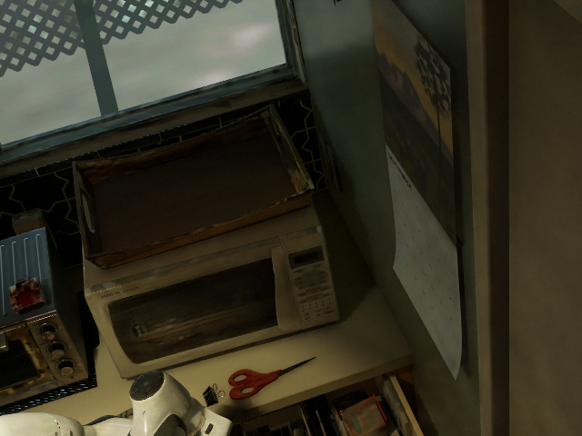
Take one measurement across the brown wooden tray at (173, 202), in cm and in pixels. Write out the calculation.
True size ≈ 50.8 cm
Opposite edges: (78, 218), (299, 154)
Size in pixels = √((299 - 78)² + (218 - 154)²) = 230 px
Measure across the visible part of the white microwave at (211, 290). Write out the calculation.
True size ≈ 51.9 cm
Opposite edges: (91, 314), (330, 268)
Size in pixels = √((330 - 91)² + (314 - 268)²) = 243 px
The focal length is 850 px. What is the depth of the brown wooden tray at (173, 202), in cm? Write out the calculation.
Depth = focal length × true size / size in pixels = 850 × 50.8 / 230 = 187.7 cm
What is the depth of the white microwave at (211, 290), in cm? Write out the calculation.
Depth = focal length × true size / size in pixels = 850 × 51.9 / 243 = 181.5 cm
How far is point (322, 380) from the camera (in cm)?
187.0
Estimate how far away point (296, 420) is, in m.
1.990
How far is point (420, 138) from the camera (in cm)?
125.4
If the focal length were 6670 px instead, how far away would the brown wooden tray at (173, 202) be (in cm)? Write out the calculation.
Depth = focal length × true size / size in pixels = 6670 × 50.8 / 230 = 1473.2 cm
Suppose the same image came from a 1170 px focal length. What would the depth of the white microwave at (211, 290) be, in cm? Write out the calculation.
Depth = focal length × true size / size in pixels = 1170 × 51.9 / 243 = 249.9 cm
